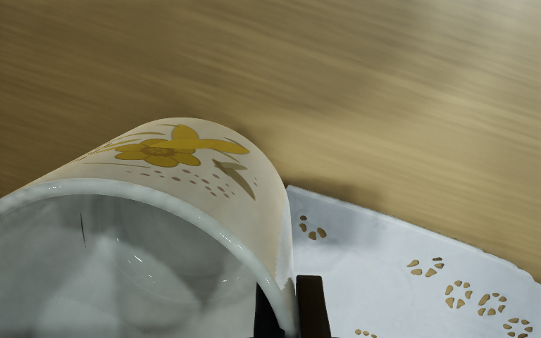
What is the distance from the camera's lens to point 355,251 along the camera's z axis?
26.5 cm

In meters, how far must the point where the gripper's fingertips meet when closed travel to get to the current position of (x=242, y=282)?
0.06

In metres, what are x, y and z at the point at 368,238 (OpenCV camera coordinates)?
(0.042, 0.030, 0.261)

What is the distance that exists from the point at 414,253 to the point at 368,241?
0.02 meters

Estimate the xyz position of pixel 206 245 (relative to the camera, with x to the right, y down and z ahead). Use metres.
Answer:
(-0.024, 0.029, 0.233)

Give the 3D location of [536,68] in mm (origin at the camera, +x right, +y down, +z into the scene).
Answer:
(101, -38, 231)

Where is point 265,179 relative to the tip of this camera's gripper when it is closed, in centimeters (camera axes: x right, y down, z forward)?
(-0.7, -3.6, 2.1)

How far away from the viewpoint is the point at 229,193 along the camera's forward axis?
15.8 centimetres

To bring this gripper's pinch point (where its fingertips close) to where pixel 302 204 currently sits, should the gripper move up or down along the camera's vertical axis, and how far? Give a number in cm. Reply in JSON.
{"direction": "up", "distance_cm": 2.4}

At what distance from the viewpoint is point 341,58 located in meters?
0.24

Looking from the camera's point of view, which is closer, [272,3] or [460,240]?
[272,3]

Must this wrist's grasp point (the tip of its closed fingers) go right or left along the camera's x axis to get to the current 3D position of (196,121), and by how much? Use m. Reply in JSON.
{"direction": "left", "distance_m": 0.031}

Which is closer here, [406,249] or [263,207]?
[263,207]

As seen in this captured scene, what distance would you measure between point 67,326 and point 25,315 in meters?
0.02

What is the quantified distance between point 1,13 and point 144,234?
0.11m

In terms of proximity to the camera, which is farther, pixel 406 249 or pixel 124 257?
pixel 406 249

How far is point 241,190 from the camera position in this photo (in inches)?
6.56

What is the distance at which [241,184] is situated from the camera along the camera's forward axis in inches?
6.69

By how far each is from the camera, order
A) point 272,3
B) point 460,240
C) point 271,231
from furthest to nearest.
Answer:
1. point 460,240
2. point 272,3
3. point 271,231

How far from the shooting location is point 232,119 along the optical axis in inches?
9.87

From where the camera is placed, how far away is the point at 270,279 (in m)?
0.14

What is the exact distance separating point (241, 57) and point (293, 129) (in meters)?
0.04

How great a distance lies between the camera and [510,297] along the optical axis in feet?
0.87

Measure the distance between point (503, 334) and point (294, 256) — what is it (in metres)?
0.10

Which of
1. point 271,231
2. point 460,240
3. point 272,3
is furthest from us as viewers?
point 460,240

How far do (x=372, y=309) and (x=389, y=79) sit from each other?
10.5 centimetres

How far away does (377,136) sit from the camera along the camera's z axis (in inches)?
9.71
